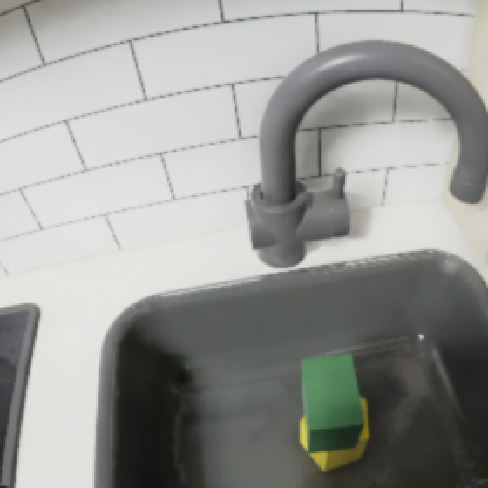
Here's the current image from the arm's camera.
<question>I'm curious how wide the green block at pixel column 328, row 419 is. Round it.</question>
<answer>3 centimetres.</answer>
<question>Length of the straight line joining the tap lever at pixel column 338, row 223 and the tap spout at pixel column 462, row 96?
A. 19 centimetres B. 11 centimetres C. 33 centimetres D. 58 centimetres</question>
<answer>B</answer>
